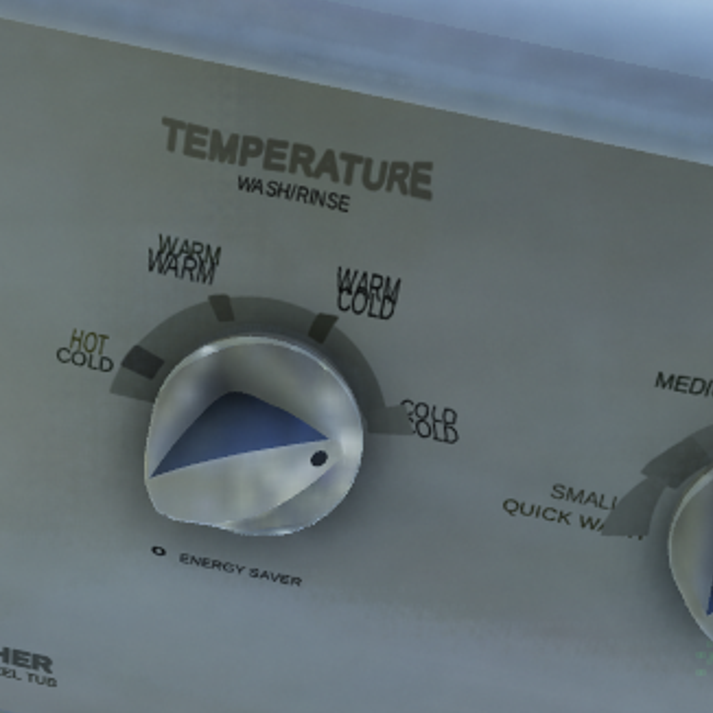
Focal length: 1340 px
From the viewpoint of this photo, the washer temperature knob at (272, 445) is 22.3 cm away.
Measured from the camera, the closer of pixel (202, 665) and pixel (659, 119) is pixel (659, 119).
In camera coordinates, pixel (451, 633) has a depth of 25.9 cm.
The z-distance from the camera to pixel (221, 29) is 20.8 cm.
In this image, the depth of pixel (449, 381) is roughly 24.2 cm.
